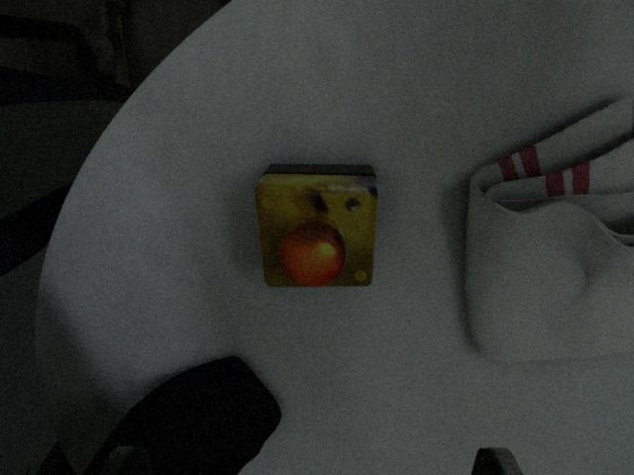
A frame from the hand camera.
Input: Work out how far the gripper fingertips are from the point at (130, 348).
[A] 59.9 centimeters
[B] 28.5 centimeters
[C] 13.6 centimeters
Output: B
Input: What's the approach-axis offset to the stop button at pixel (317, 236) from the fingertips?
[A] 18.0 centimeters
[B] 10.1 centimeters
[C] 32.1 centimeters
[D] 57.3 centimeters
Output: B
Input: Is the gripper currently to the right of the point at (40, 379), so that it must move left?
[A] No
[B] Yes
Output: B
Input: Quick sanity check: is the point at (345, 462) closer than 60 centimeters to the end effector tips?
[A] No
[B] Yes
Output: B
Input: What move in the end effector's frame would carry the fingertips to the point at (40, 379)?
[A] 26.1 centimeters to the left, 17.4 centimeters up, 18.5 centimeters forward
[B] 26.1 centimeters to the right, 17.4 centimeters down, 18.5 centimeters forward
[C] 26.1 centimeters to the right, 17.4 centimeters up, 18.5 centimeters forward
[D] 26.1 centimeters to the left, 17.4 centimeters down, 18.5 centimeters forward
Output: D
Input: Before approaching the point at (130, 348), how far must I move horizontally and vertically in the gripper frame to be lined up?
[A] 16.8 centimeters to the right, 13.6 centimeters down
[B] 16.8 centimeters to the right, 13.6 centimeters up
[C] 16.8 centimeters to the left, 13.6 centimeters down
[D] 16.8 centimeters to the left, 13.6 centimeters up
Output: C
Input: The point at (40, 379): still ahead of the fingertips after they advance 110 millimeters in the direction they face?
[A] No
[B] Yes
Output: B
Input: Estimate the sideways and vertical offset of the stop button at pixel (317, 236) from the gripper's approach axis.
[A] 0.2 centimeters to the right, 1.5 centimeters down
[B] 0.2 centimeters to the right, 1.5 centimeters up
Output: B
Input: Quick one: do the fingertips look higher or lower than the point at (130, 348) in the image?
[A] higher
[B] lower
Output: B
